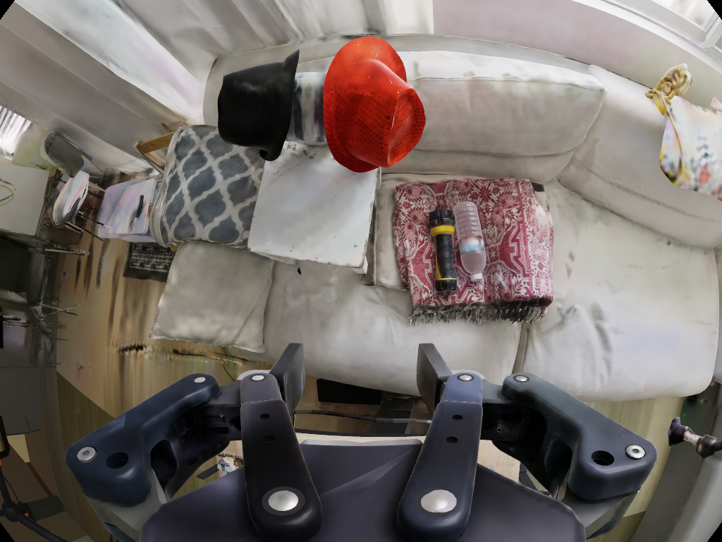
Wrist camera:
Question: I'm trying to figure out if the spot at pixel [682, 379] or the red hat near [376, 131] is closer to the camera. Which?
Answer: the red hat near [376, 131]

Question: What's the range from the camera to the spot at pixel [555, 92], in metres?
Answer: ~0.479 m

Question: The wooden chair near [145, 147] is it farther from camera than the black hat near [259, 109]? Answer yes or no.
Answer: yes

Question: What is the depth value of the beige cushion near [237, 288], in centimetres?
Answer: ~82.7 cm

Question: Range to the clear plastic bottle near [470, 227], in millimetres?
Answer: ~695 mm

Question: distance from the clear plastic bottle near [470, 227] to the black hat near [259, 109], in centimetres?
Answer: ~53.1 cm

